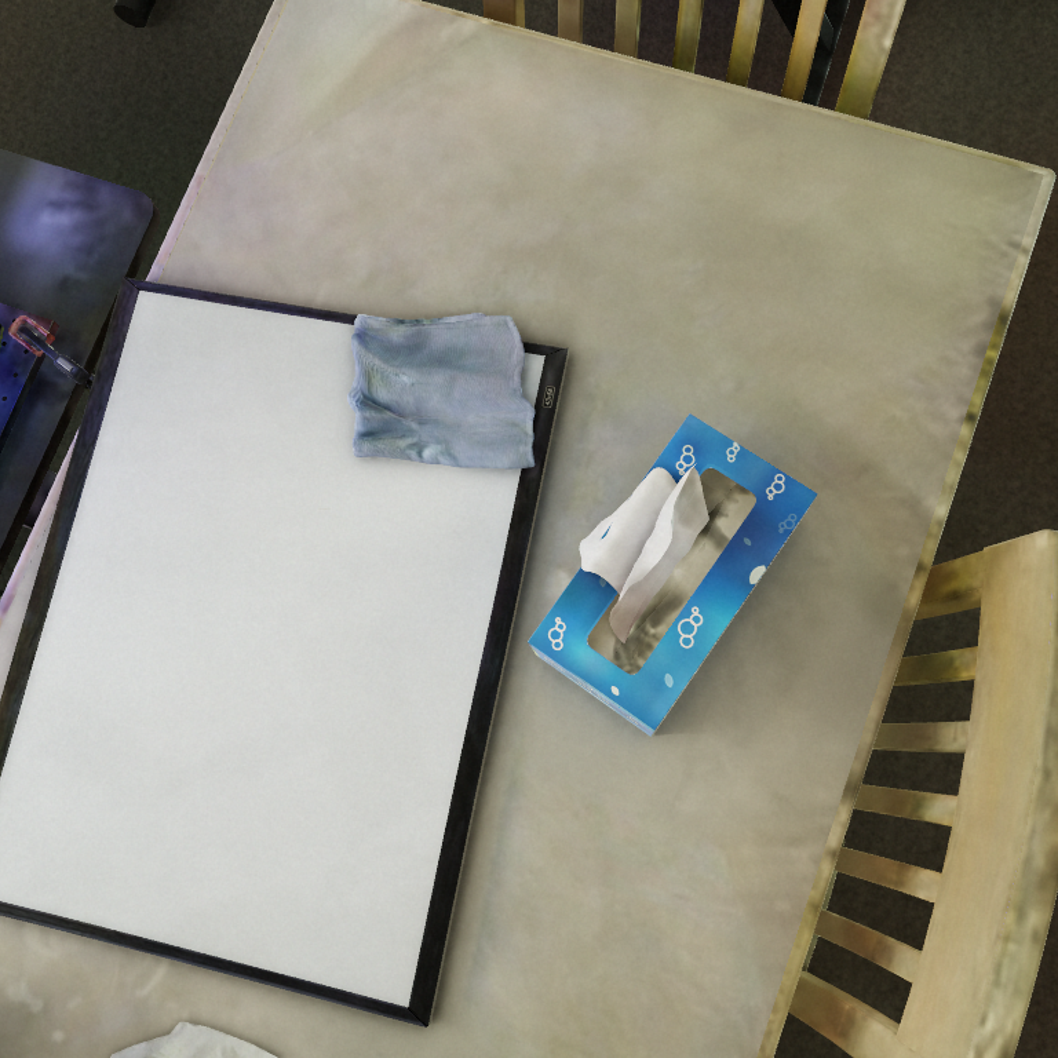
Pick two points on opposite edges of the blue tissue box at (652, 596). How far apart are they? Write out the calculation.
Real size ≈ 22.8 cm
Opposite edges: (588, 691), (752, 453)
Apparent size = √((752 - 588)² + (691 - 453)²) = 289 px
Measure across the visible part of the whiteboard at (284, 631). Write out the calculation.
Real size ≈ 43.4 cm
Opposite edges: (38, 567), (499, 688)
Apparent size = √((499 - 38)² + (688 - 567)²) = 477 px
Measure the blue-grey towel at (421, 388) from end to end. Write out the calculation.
Real size ≈ 15.2 cm
Opposite edges: (351, 387), (521, 391)
Apparent size = √((521 - 351)² + (391 - 387)²) = 170 px
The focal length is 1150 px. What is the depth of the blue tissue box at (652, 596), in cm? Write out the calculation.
Distance from the camera = focal length × real size / apparent size = 1150 × 22.8 / 289 = 90.7 cm
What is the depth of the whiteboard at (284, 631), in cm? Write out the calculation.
Distance from the camera = focal length × real size / apparent size = 1150 × 43.4 / 477 = 104.6 cm
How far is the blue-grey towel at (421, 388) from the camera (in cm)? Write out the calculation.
Distance from the camera = focal length × real size / apparent size = 1150 × 15.2 / 170 = 102.8 cm
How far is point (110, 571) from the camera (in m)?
1.03
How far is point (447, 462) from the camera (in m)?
1.01
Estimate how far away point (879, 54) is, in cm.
109.4
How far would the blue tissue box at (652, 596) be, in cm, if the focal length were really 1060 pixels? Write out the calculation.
Distance from the camera = focal length × real size / apparent size = 1060 × 22.8 / 289 = 83.6 cm
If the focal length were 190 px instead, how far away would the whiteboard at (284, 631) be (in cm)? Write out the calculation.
Distance from the camera = focal length × real size / apparent size = 190 × 43.4 / 477 = 17.3 cm
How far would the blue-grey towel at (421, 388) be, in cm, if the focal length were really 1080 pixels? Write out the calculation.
Distance from the camera = focal length × real size / apparent size = 1080 × 15.2 / 170 = 96.6 cm
